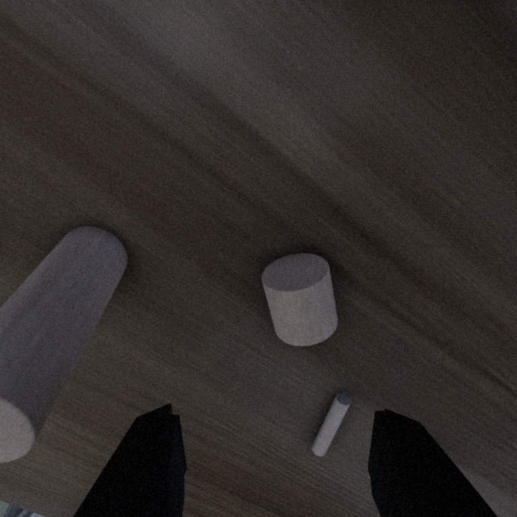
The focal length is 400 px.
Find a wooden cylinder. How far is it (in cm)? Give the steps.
Location: (306, 316)
Edge pixels: (292, 254), (307, 345)
Size in pixels = sqrt((307 - 292)^2 + (345 - 254)^2) = 92 px
Real size: about 4.1 cm
Distance from the camera = focal length * real size / size in pixels = 400 * 4.1 / 92 = 17.8 cm
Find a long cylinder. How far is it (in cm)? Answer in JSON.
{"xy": [66, 307], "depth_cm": 13.1}
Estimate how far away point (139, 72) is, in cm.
14.4
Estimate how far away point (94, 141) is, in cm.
15.6
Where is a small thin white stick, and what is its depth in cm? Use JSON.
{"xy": [337, 411], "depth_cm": 22.5}
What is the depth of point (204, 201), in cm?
16.9
